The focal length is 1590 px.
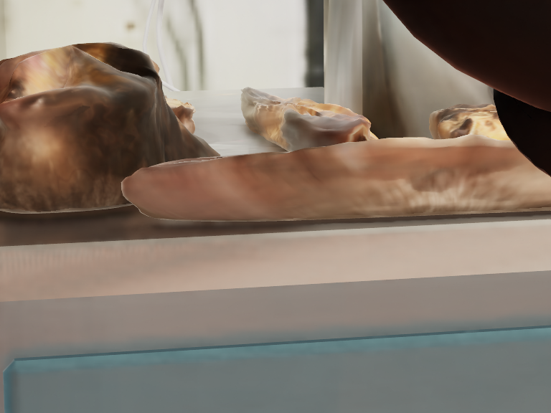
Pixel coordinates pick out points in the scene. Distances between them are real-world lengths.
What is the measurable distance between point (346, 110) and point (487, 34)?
584 millimetres

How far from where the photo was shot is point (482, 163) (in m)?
0.811

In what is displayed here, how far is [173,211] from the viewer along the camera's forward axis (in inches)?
31.29

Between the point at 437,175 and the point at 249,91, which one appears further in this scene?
the point at 249,91

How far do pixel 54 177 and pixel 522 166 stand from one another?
239mm

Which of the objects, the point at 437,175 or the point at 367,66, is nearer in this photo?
the point at 437,175

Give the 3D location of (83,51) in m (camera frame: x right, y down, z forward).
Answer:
(-0.110, -0.089, 0.916)

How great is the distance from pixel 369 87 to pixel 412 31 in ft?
2.015

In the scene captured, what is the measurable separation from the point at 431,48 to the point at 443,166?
0.997ft

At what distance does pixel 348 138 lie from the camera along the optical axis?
957 millimetres

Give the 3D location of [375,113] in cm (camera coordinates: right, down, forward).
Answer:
(7.0, -6.5, 111.4)

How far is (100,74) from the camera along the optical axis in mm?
871

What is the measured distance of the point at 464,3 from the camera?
479mm

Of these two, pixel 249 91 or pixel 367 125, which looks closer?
pixel 367 125

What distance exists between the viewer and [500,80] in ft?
1.633

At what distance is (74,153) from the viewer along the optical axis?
818 millimetres

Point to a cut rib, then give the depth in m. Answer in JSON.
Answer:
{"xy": [314, 173], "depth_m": 0.795}

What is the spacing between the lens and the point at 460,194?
0.811 metres
